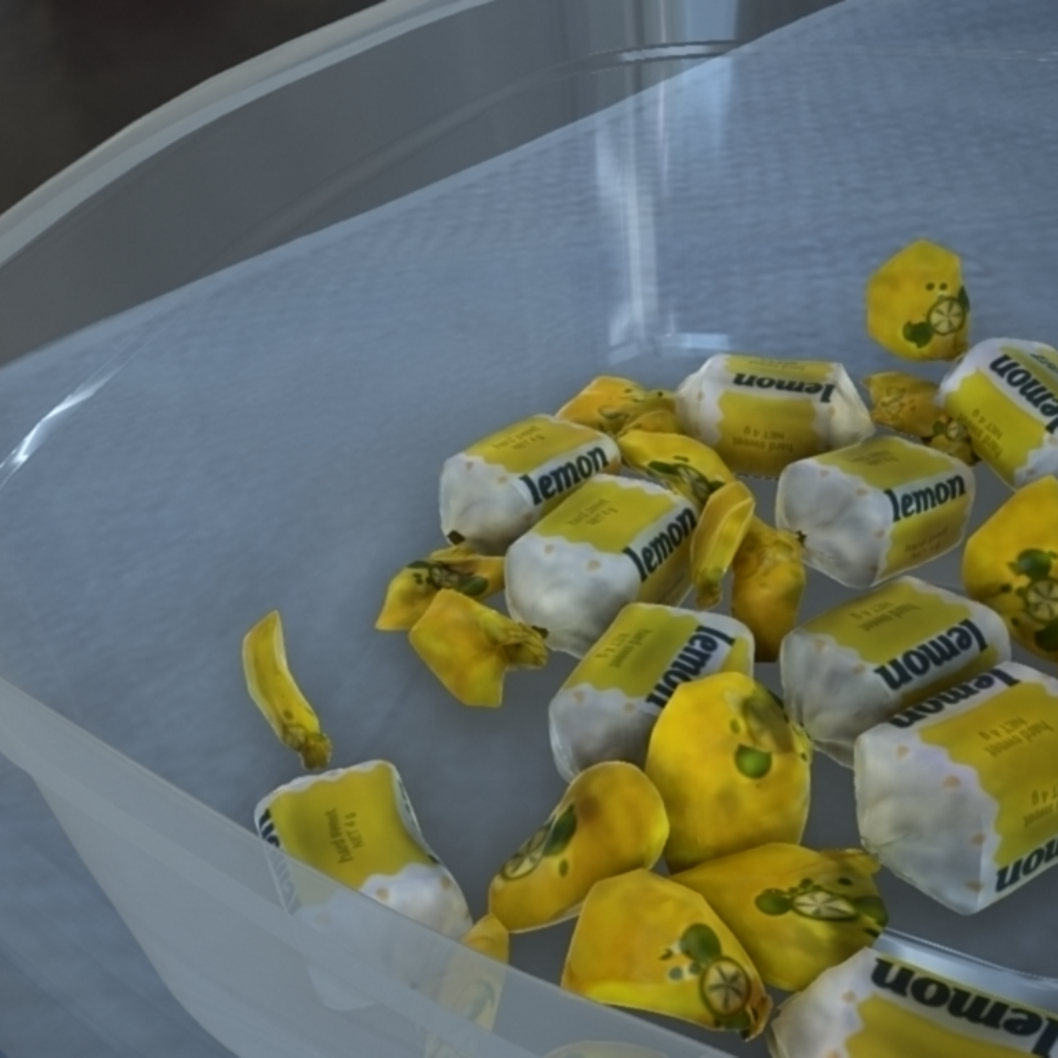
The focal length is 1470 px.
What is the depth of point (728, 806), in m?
0.13
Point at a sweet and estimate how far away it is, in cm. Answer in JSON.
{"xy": [920, 513], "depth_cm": 15.8}
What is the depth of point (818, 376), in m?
0.18
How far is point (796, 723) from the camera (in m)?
0.14
